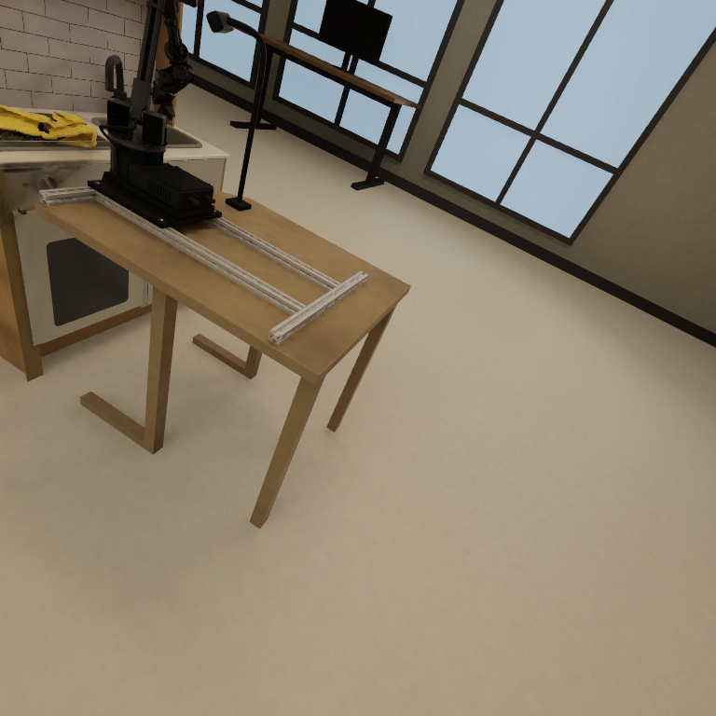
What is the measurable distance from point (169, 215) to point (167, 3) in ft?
1.368

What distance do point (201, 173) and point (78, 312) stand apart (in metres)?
0.505

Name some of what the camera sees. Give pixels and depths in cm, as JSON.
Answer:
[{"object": "yellow cloth", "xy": [62, 127], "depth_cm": 86.7}]

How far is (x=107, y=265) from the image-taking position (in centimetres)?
102.0

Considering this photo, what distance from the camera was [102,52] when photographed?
102.2 centimetres

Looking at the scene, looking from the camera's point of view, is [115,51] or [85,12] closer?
[85,12]

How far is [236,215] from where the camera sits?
0.921 meters

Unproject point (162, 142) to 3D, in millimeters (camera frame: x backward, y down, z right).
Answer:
(-757, -406, -367)

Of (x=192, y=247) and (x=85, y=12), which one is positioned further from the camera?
(x=85, y=12)

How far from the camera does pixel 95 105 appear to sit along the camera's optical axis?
107.4 cm

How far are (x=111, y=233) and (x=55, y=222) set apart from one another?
9.2 centimetres

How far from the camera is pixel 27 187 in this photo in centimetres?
77.1

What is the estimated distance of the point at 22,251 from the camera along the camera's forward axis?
821mm

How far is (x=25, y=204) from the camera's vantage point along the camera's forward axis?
2.569ft

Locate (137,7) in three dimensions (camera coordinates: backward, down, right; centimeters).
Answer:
(-104.0, -90.5, -57.0)

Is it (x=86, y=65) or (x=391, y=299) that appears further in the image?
(x=86, y=65)

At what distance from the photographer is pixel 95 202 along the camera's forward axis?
0.747 metres

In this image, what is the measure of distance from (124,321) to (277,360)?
35.70 inches
